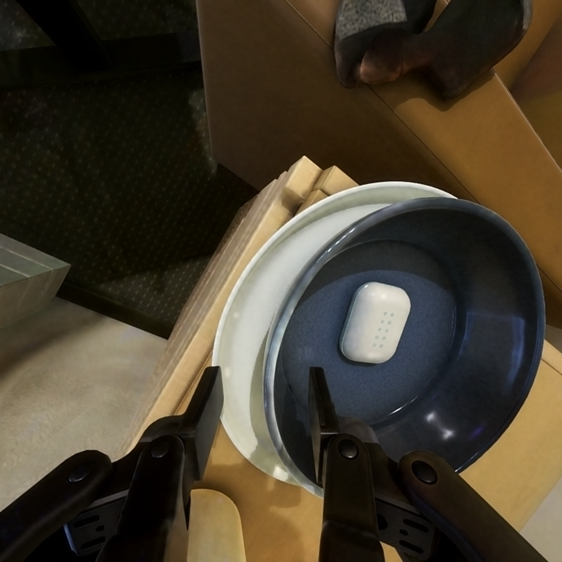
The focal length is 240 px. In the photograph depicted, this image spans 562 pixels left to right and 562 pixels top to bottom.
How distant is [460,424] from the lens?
17.8cm

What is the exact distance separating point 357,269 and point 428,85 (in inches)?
7.18

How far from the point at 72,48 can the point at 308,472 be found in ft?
2.921

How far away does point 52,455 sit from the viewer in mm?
351

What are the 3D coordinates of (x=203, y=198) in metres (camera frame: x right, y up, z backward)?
(-0.263, 0.280, -0.821)

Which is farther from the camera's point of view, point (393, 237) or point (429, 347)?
point (429, 347)

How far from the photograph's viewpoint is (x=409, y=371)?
0.200 meters

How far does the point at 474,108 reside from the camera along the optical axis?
0.227 meters

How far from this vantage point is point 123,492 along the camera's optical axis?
63 mm

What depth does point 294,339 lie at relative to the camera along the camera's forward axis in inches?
6.61

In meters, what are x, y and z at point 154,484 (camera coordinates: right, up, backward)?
(-0.031, -0.050, -0.059)

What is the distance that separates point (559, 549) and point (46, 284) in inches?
45.88

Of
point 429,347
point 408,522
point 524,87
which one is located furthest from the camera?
point 524,87

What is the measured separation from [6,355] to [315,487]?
0.618 metres

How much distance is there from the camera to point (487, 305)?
0.171 m

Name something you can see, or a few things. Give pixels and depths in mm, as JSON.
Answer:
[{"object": "white rounded box", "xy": [370, 342], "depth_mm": 169}]

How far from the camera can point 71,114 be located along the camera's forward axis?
2.256 feet

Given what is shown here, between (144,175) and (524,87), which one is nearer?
(524,87)
